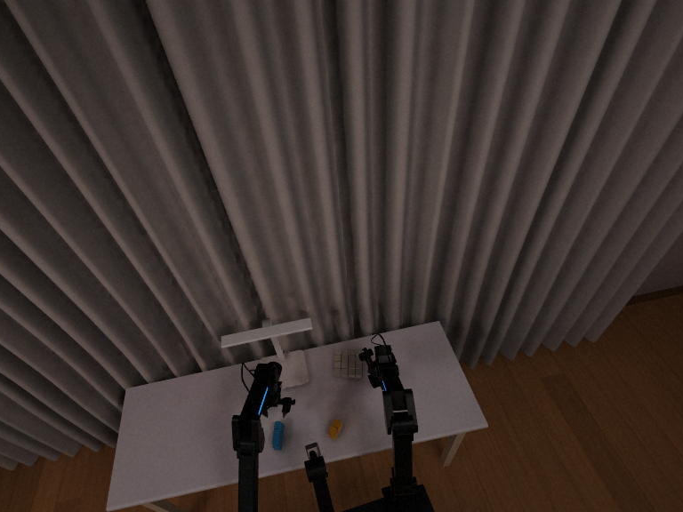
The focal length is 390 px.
what is distance of the white lamp stand near (289, 376) to the camera
Report lengths in meters.
Answer:
1.70 meters
Estimate the distance from the camera to point (308, 132). Report lengths in meters.
Answer:
1.07 meters
Which one is more in the foreground, point (234, 278) or point (585, 421)?
Answer:
point (234, 278)
